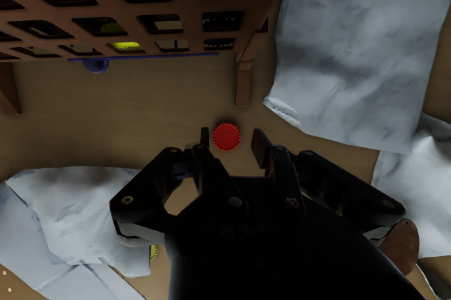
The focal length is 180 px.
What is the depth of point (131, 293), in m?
0.25
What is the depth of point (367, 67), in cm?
19.2
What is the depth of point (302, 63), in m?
0.18
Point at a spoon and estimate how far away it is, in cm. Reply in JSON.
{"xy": [440, 290], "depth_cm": 23.7}
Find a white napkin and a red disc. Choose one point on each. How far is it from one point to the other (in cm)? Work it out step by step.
White napkin: pixel (385, 49), depth ≈ 18.8 cm
Red disc: pixel (229, 137), depth ≈ 20.7 cm
Difference across the image ≈ 18.5 cm
Depth difference = 20.7 − 18.8 = 1.9 cm
Straight-line distance = √(difference across the image² + depth difference²) = √(18.5² + 1.9²) = 18.6 cm
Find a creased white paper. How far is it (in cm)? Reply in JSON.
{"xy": [95, 297], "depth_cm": 25.0}
